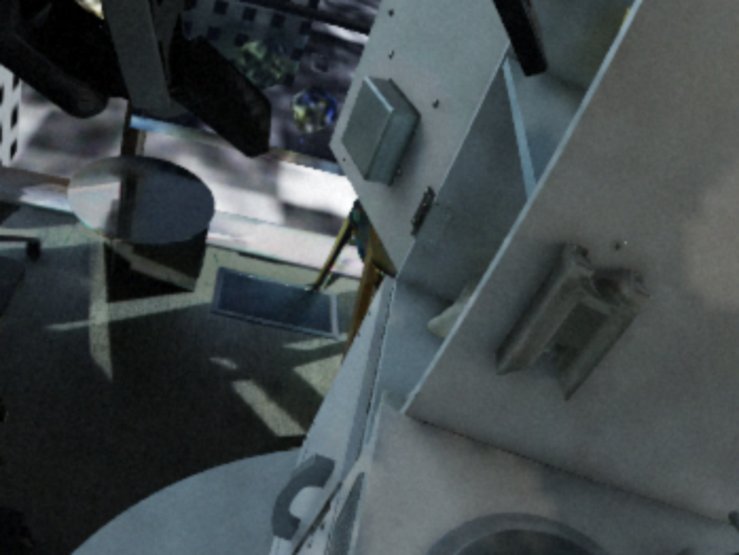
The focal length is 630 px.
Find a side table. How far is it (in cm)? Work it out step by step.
Position in the image: (166, 229)
Edge pixels: (74, 214), (209, 224)
Span in the image = √((209 − 74)² + (224 − 214)²) = 135 px
Real span ≈ 38.9 cm
Distance from the camera = focal length × real span / span in the image = 630 × 38.9 / 135 = 181.5 cm
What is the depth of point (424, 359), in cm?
53.9
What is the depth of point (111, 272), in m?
2.00
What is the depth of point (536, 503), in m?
0.35
